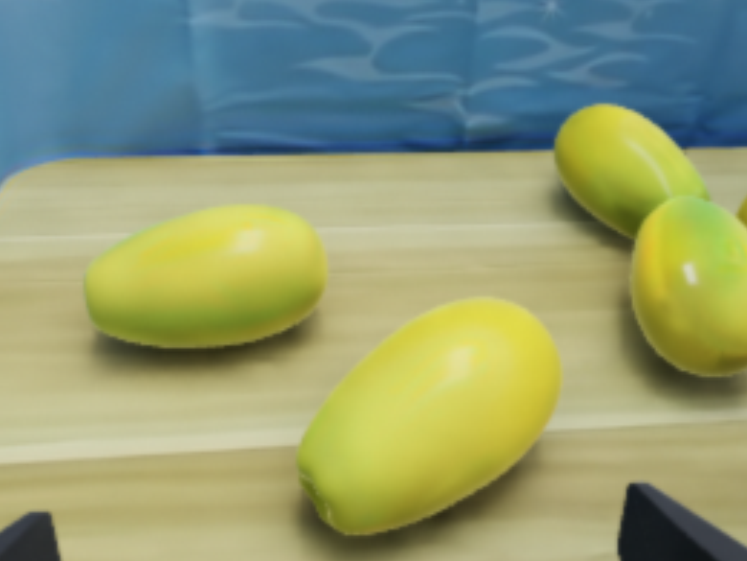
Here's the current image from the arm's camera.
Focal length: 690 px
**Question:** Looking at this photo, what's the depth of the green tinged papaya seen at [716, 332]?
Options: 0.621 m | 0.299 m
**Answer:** 0.299 m

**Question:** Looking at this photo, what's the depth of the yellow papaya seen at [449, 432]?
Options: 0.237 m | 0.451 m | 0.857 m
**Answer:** 0.237 m

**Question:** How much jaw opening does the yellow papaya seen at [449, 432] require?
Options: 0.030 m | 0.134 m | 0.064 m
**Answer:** 0.064 m

